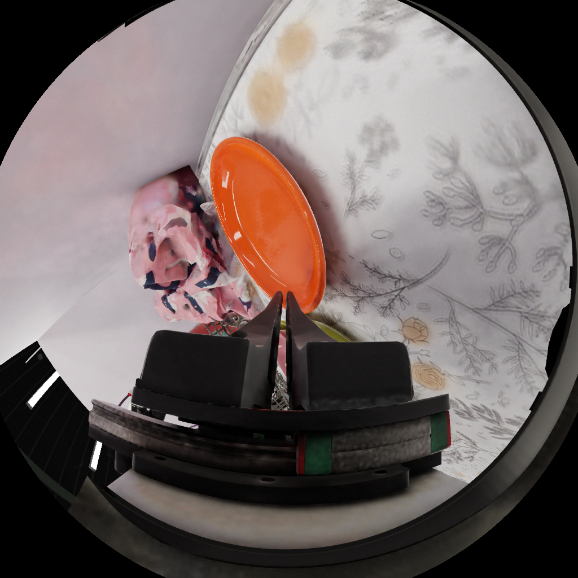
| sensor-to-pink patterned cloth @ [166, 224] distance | 22.2 cm |
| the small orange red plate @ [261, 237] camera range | 19.2 cm |
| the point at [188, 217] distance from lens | 23.6 cm |
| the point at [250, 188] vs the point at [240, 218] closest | The point at [250, 188] |
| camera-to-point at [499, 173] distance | 3.7 cm |
